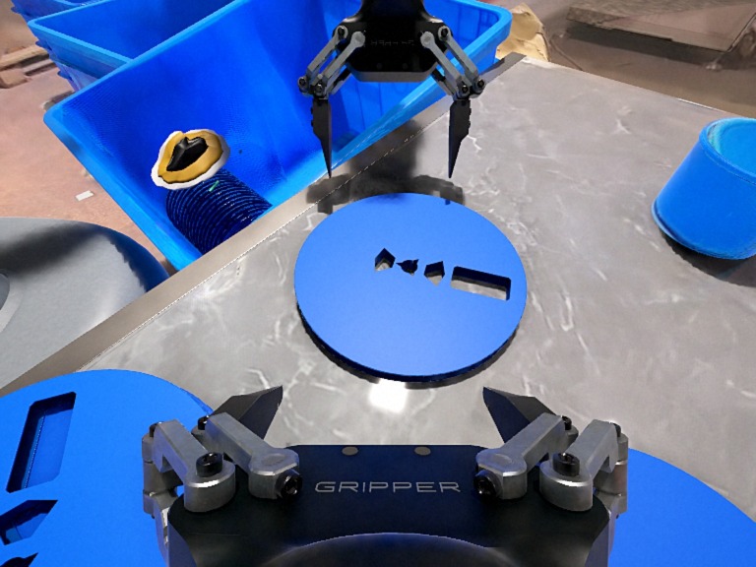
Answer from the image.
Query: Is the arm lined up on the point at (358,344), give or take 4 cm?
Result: yes
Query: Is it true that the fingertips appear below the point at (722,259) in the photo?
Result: yes
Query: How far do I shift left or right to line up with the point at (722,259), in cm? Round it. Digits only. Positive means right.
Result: 29
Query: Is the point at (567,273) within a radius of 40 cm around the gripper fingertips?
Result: yes
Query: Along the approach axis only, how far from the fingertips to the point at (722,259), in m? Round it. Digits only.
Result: 0.10
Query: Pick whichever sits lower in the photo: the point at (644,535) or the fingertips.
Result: the point at (644,535)
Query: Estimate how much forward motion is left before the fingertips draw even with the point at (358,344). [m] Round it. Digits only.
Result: 0.04
